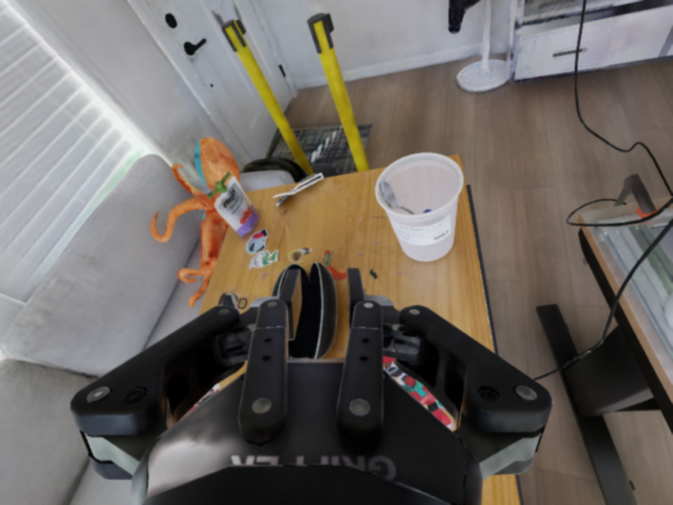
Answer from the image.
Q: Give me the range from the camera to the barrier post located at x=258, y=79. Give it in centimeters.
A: around 157.3 cm
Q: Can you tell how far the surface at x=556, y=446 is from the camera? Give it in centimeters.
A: around 106.4 cm
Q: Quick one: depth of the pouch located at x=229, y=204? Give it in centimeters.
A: around 63.8 cm
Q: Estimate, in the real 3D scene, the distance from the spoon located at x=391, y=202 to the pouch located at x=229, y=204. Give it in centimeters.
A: around 33.3 cm
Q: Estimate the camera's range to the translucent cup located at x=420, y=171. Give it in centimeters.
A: around 48.8 cm
